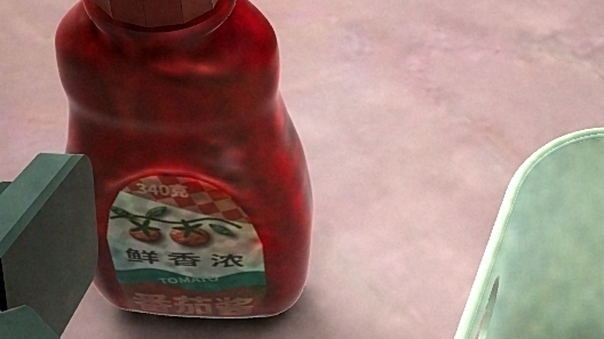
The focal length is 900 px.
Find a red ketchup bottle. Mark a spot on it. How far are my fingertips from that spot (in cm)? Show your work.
Where the fingertips would meet: at (358, 206), depth ≈ 15.3 cm
Red ketchup bottle: at (174, 30), depth ≈ 21.9 cm
Ahead = object depth − fingertip depth = 21.9 − 15.3 = 6.6 cm
Right of the fingertips ≈ -4.8 cm
Down from the fingertips ≈ -4.2 cm
Total distance = √(ahead² + right² + down²) = √(6.6² + (-4.8)² + (-4.2)²) = 9.2 cm
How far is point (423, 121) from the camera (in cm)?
40.8
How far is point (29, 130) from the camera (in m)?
0.383
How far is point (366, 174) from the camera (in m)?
0.384
